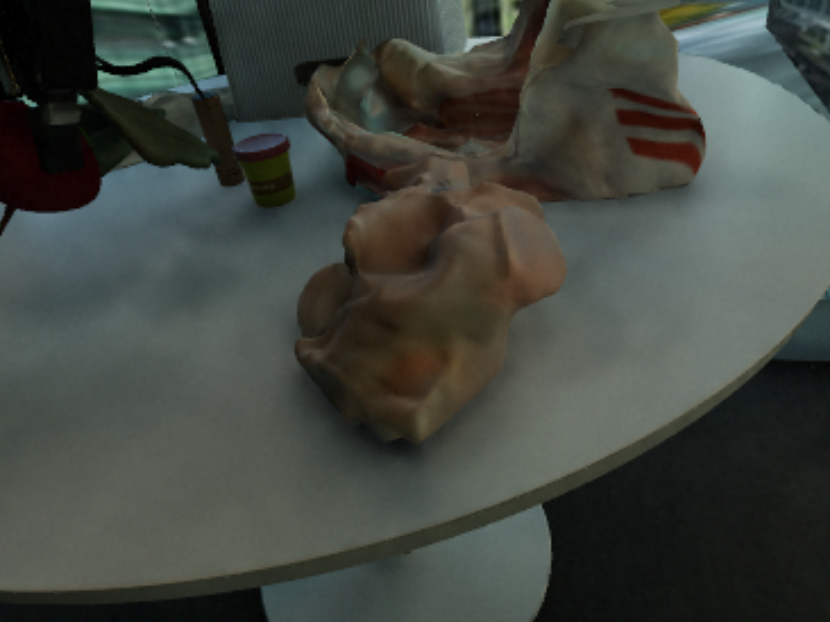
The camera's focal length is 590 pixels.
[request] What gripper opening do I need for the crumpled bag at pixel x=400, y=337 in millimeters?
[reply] 102 millimetres
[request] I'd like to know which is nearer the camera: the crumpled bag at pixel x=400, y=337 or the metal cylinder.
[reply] the crumpled bag
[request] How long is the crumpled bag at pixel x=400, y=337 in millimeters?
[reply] 155 millimetres
